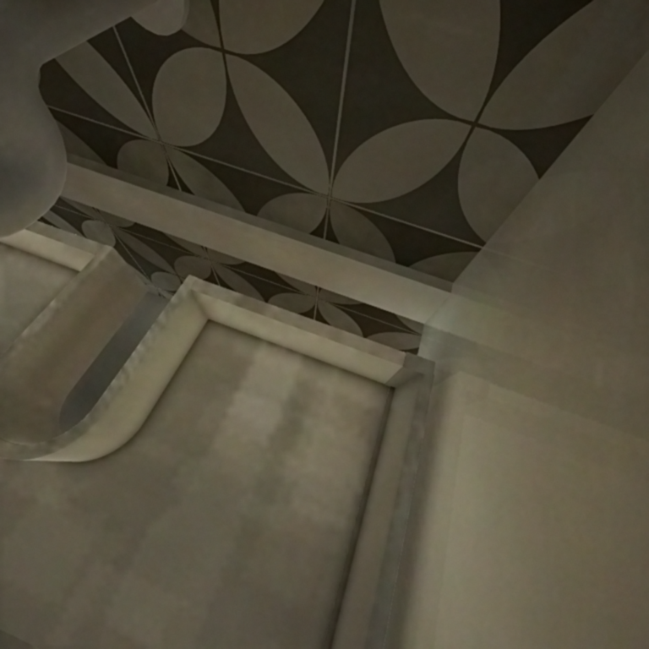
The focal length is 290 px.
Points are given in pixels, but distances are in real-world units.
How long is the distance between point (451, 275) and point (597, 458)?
0.965 feet

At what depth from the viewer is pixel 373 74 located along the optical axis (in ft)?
0.758

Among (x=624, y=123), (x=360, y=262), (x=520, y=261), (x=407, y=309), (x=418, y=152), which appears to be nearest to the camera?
(x=624, y=123)

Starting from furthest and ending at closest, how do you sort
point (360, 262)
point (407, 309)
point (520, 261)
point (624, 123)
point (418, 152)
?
point (407, 309)
point (360, 262)
point (418, 152)
point (520, 261)
point (624, 123)

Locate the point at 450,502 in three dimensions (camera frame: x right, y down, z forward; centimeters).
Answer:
(9.1, 12.8, 20.9)

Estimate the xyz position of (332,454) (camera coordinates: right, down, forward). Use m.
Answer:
(0.009, 0.145, 0.324)

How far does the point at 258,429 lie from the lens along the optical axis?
12.97 inches

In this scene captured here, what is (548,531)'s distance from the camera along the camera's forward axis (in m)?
0.126

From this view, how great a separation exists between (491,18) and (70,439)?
440mm

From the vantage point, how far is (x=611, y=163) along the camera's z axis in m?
0.170

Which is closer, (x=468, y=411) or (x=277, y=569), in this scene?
(x=468, y=411)

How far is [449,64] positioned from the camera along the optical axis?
0.211 metres

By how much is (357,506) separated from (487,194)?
1.112ft

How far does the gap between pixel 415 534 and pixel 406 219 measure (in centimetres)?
31.1

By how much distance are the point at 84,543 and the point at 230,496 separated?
0.443ft

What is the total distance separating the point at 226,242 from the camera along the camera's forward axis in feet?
1.511

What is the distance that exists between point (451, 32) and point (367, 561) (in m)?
0.410

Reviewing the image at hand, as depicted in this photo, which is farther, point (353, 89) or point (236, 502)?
point (236, 502)

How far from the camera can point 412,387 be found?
30.8cm

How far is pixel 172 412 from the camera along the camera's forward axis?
1.083ft

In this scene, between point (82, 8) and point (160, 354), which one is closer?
point (82, 8)

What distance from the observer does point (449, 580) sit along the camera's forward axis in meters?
0.180

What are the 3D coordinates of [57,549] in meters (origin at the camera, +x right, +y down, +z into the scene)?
(-0.248, 0.209, 0.270)
